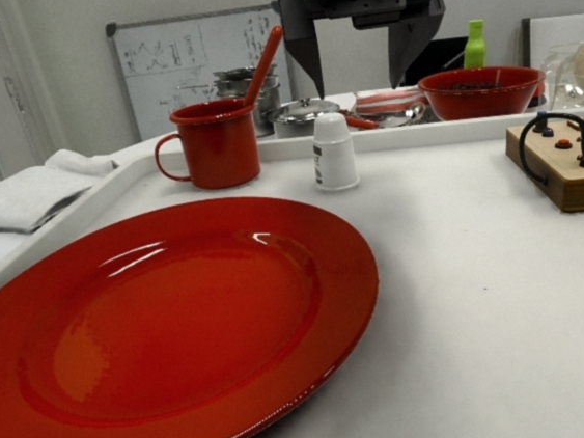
Which one is closer up, pixel column 36, row 257 or the red plate at pixel column 59, row 351?
Answer:
The red plate at pixel column 59, row 351
Pick the farther one: the red mug at pixel column 217, row 163 or the green bottle at pixel column 472, row 55.
Answer:
The green bottle
Of pixel column 129, row 83 and the white shaker at pixel column 339, row 175, which sits deeper in the scene?
Answer:
Pixel column 129, row 83
How much is the distance from the white shaker at pixel column 339, row 175 to the red plate at pixel column 59, row 351?
Answer:
26.7 cm
Is pixel column 558, row 310 farther from the camera than pixel column 380, row 173, or is it the other way around?
Answer:
Pixel column 380, row 173
